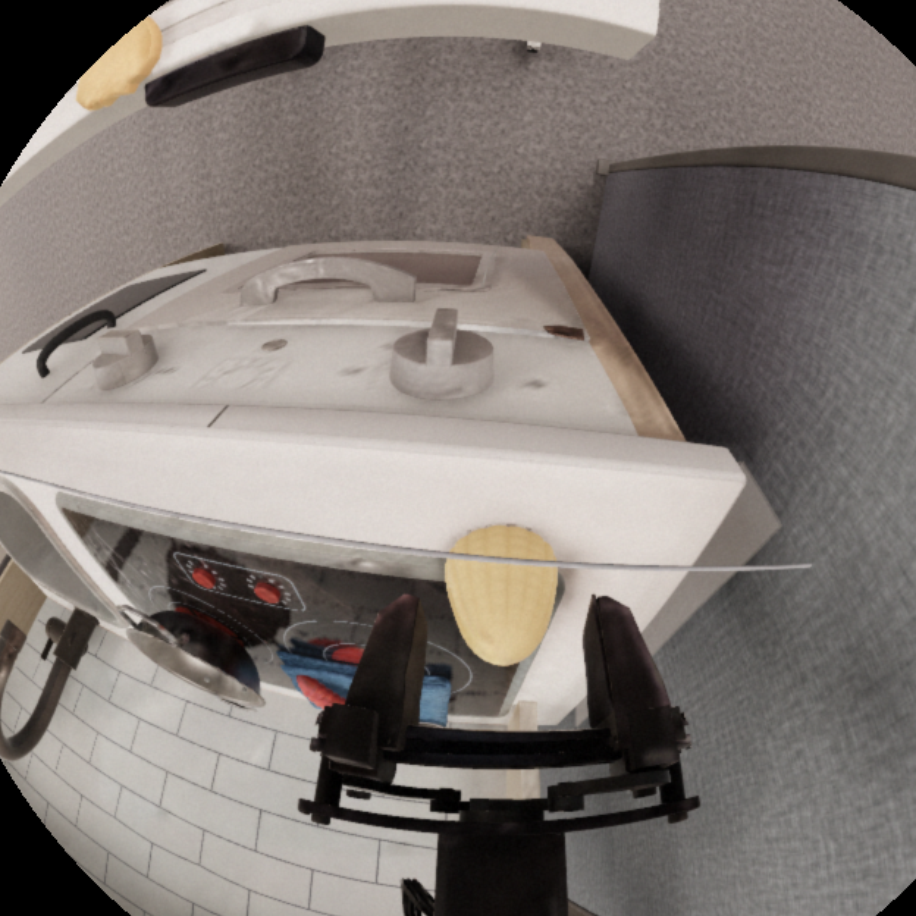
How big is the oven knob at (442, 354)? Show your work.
Physical size ≈ 3.7 cm
Endpoints: (391, 354), (493, 354)
Size in the image = 493 − 391 = 102 px
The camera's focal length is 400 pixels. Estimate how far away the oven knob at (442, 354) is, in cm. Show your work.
Depth = focal length × physical size / size in the image = 400 × 3.7 / 102 = 14.5 cm
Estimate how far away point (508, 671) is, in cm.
19.2
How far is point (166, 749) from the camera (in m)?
0.20
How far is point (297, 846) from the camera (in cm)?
17.6
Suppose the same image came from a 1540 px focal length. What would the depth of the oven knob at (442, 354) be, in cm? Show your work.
Depth = focal length × physical size / size in the image = 1540 × 3.7 / 102 = 55.9 cm
